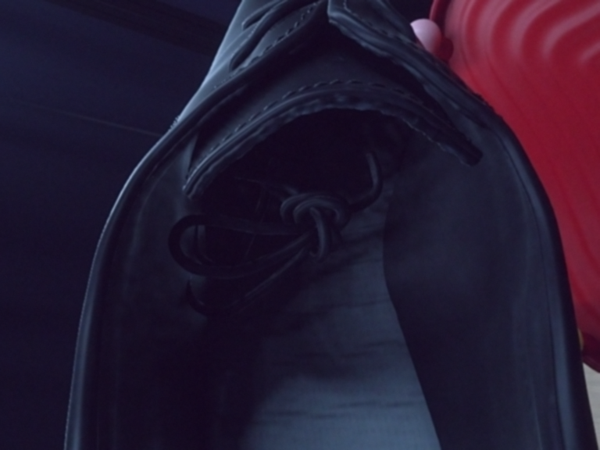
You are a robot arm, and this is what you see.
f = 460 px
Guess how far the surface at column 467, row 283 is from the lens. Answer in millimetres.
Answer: around 112 millimetres
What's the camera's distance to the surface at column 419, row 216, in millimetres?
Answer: around 141 millimetres
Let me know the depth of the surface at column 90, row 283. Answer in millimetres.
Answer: around 77 millimetres
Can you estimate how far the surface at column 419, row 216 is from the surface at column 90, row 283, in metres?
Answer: around 0.096 metres
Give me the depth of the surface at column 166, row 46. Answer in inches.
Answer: around 63.3 inches
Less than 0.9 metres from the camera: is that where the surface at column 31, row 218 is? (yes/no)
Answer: no
